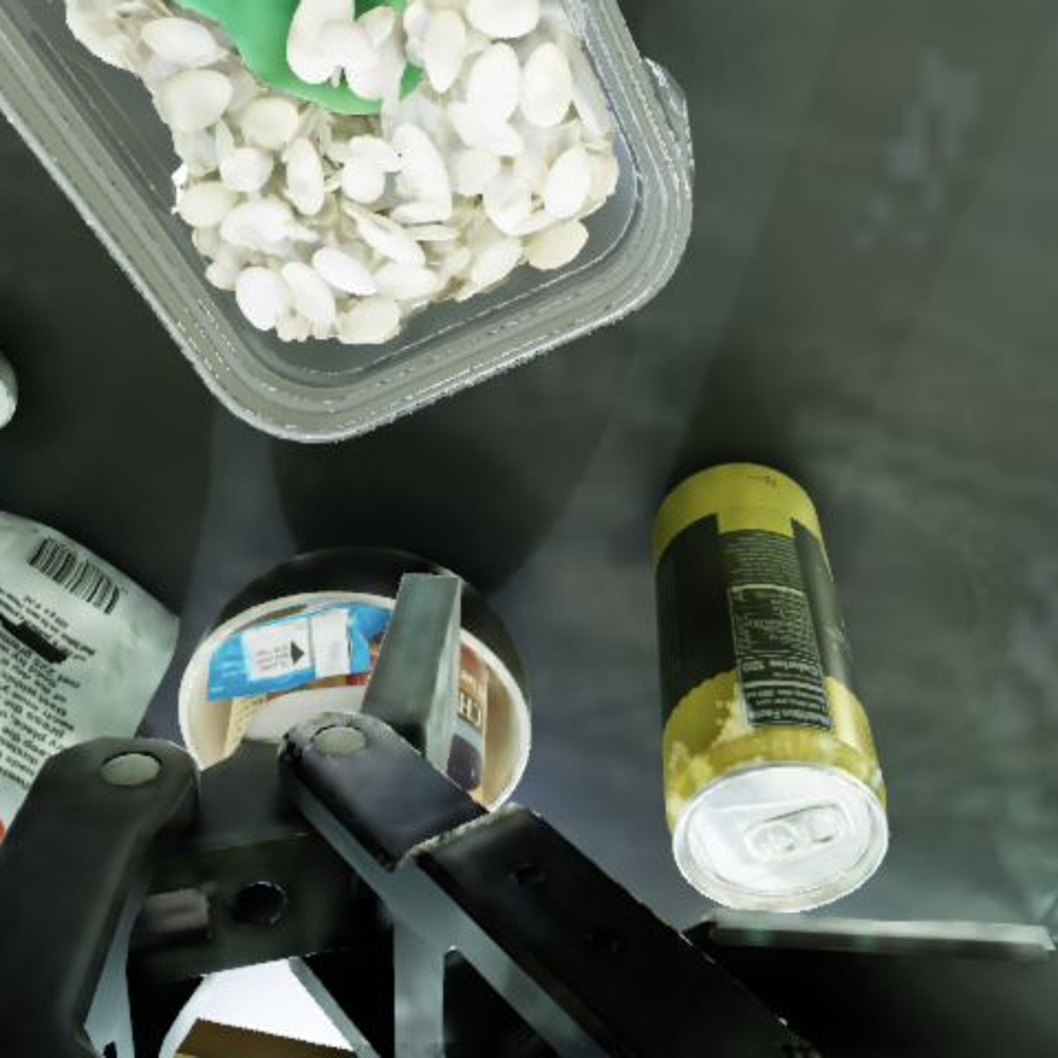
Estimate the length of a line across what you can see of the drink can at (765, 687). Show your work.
True size ≈ 5.4 cm
Edges: (661, 694), (856, 681)
Apparent size = √((856 - 661)² + (694 - 681)²) = 195 px
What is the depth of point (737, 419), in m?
0.403
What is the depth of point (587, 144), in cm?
30.6
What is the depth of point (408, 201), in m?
0.316
